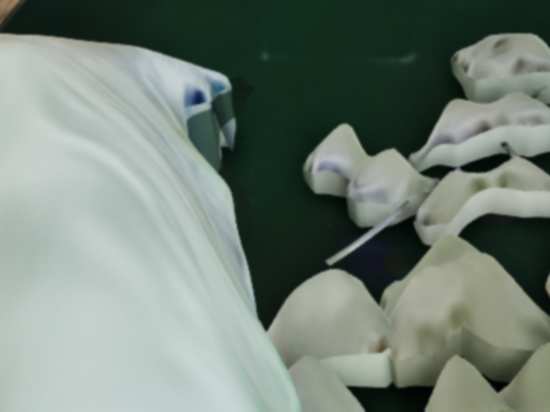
point x=401, y=260 depth (from camera) (inches)	8.0
point x=506, y=303 observed depth (inches)	6.7
more distant: point x=389, y=80 or point x=286, y=397	point x=389, y=80
further back: point x=202, y=411 or point x=14, y=159	point x=14, y=159
camera depth of point x=10, y=117 (inches)	6.1
real distance point x=10, y=117 to point x=14, y=159 (inches)	0.4
